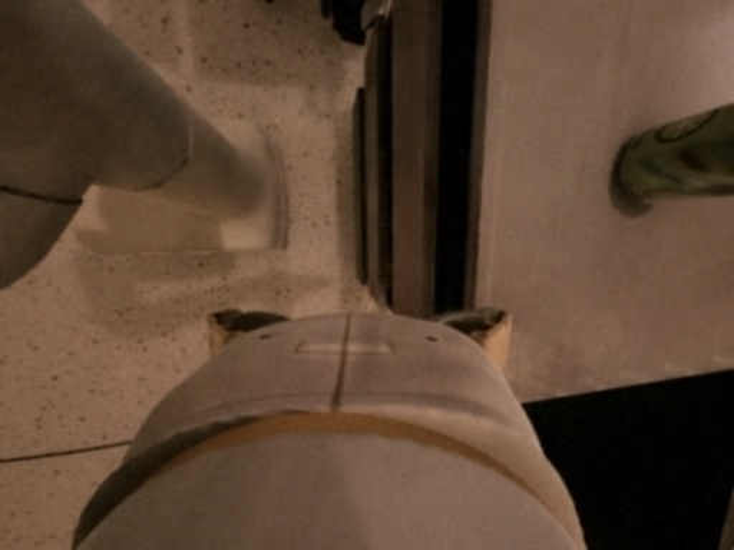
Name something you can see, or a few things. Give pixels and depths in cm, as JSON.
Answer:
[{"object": "green can", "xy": [700, 174], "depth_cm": 18.0}]

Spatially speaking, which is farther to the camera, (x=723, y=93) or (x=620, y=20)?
(x=723, y=93)

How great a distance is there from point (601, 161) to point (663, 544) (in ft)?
3.392

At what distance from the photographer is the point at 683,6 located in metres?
0.217

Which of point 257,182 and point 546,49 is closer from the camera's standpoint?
point 546,49

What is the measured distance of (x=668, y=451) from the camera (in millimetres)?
612

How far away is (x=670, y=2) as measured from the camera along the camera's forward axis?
21.4 cm

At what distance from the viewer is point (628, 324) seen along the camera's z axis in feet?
0.866

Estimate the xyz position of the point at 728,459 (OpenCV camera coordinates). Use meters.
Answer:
(0.752, 0.383, 0.520)

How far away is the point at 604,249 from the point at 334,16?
1120 mm

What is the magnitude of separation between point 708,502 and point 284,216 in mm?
1272

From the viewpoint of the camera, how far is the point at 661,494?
62.9cm

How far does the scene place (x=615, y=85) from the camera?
0.217 meters

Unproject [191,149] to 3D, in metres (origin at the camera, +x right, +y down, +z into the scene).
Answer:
(-0.231, -0.165, 0.329)

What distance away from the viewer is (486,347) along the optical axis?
97 millimetres

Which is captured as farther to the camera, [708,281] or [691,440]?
[691,440]

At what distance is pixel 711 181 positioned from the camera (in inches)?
7.01

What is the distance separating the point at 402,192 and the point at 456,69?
0.232m
